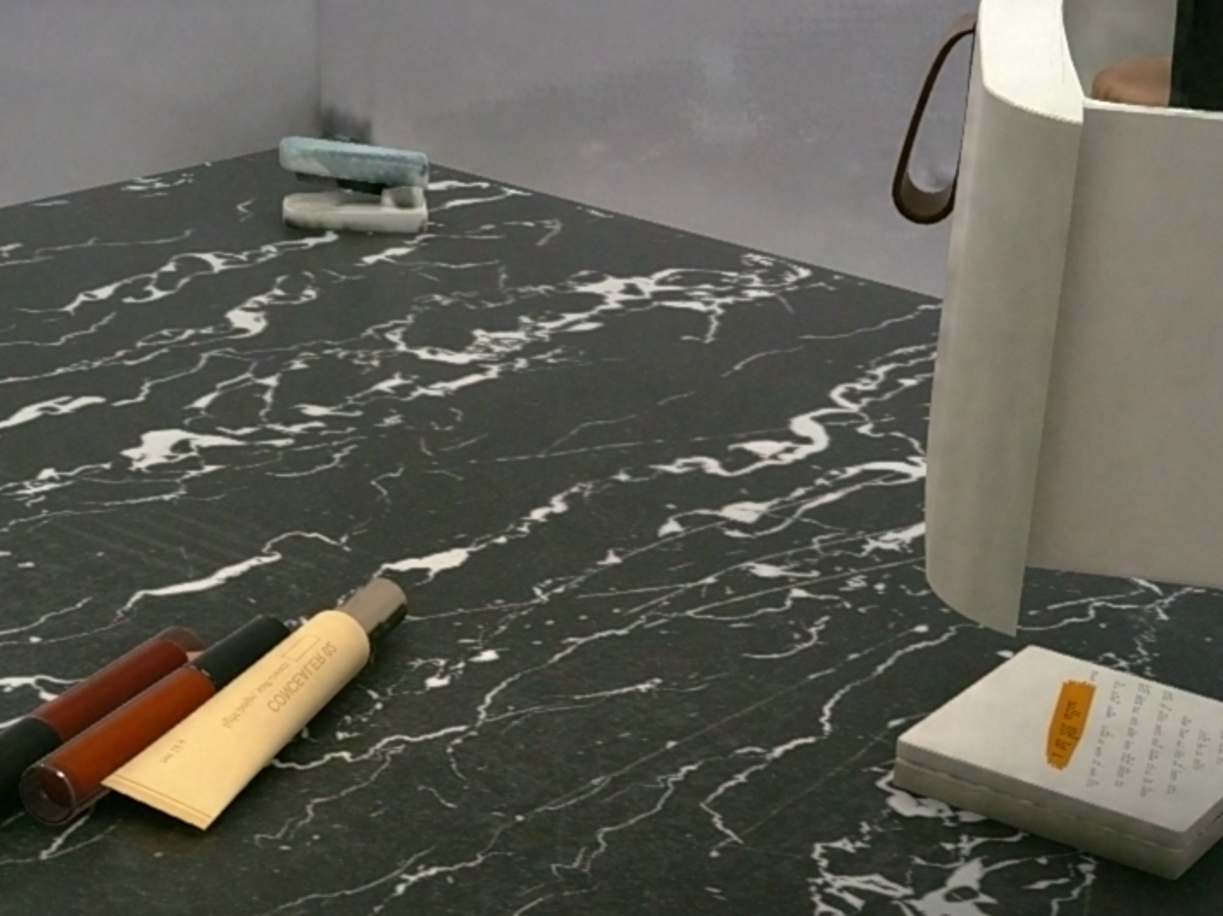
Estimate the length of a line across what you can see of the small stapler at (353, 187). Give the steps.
Real size ≈ 3.6 cm
Endpoints: (352, 231), (354, 145)
Apparent size = √((354 - 352)² + (231 - 145)²) = 86 px
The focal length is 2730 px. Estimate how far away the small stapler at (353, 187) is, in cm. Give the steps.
Distance = focal length · real size / apparent size = 2730 · 3.6 / 86 = 114.3 cm
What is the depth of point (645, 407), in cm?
95.1
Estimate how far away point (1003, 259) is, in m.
0.379
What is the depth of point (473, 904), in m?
0.627
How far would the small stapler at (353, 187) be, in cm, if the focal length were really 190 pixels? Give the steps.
Distance = focal length · real size / apparent size = 190 · 3.6 / 86 = 8.0 cm
